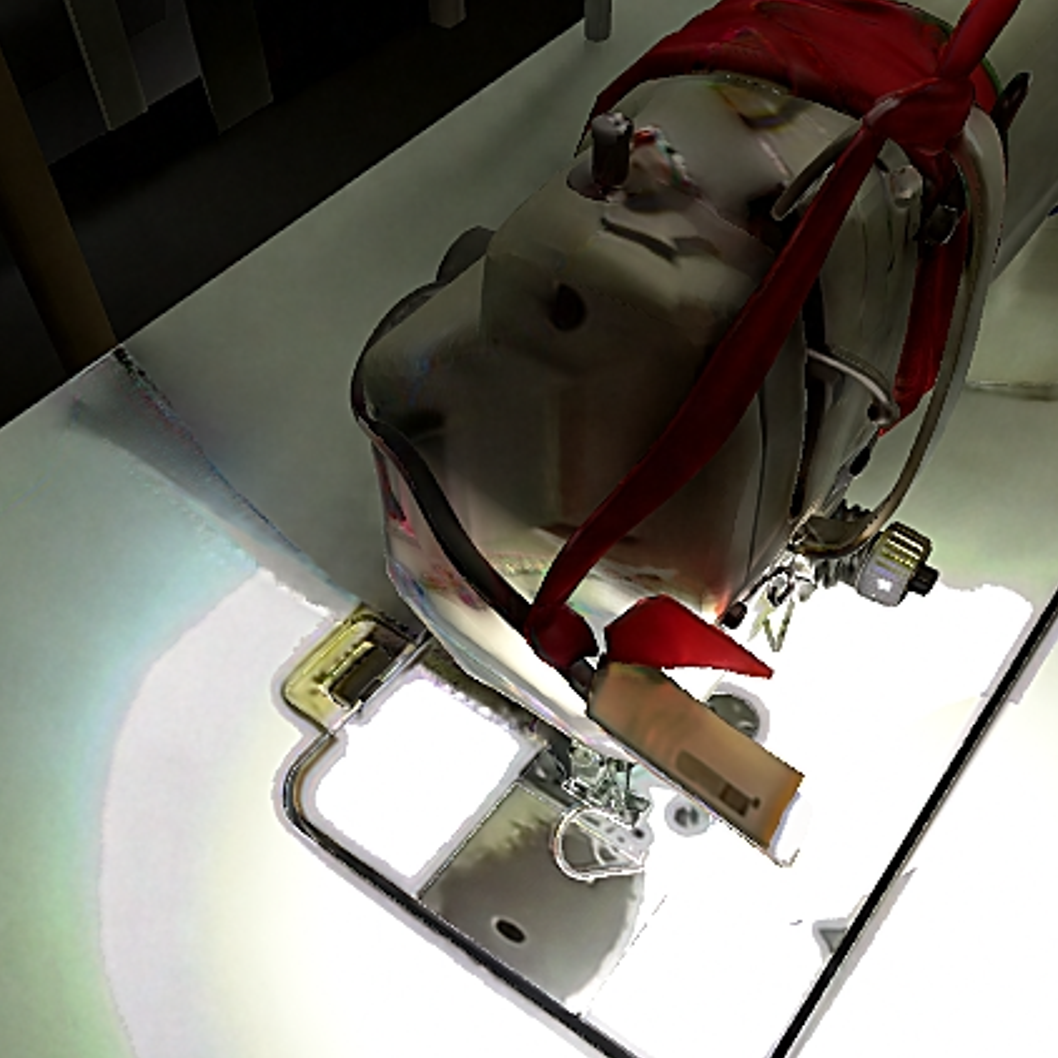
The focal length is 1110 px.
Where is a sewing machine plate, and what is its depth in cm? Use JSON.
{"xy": [590, 936], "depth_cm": 34.4}
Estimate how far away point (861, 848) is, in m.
0.358
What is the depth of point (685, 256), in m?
0.184
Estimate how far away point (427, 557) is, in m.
0.276
